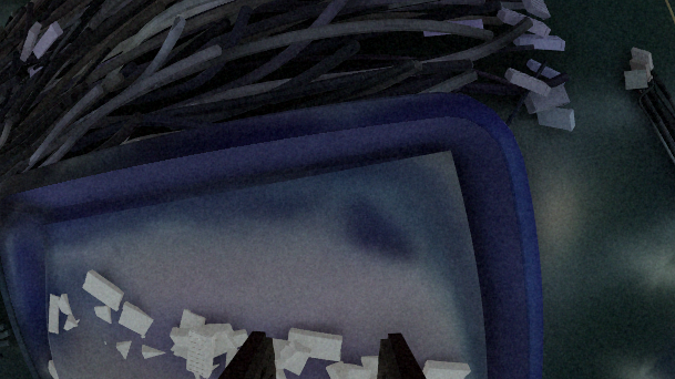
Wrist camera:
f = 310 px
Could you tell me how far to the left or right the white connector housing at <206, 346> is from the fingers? The arm's lateral step to align the jaws with the white connector housing at <206, 346> is 4.4 cm left.
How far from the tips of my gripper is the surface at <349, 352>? The straight-line distance between the gripper tips and the surface at <349, 352> is 3.9 cm.
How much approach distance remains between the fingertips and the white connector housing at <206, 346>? Only counting the approach direction, the white connector housing at <206, 346> is forward of the fingertip plane by 2.3 cm.
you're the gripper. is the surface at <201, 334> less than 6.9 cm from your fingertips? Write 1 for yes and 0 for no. 1
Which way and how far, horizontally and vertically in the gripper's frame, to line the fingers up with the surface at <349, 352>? The sideways and vertical offset from the gripper's axis to the surface at <349, 352> is 0.7 cm right and 1.5 cm down.
